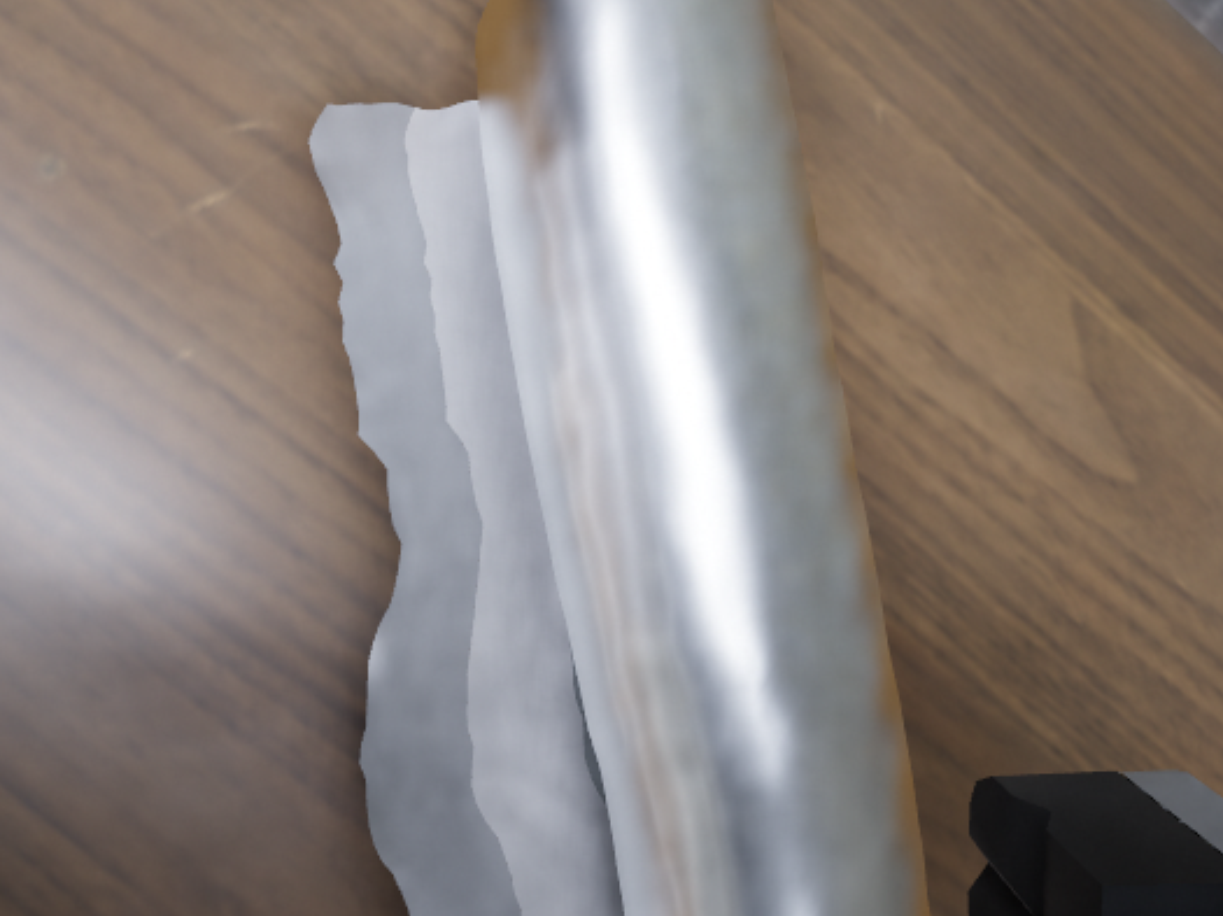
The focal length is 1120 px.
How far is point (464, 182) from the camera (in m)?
0.207
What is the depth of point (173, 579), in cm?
19.3
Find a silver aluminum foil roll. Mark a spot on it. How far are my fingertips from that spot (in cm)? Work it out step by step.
Where the fingertips would meet: at (465, 863), depth: about 8.8 cm
Silver aluminum foil roll: at (665, 304), depth: about 16.4 cm
Forward = object depth - fingertip depth = 16.4 - 8.8 = 7.6 cm
Right of the fingertips: about 3.0 cm
Down from the fingertips: about -4.4 cm
Total distance = sqrt(forward^2 + right^2 + down^2) = sqrt(7.6^2 + 3.0^2 + (-4.4)^2) = 9.3 cm
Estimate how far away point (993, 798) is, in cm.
8.3
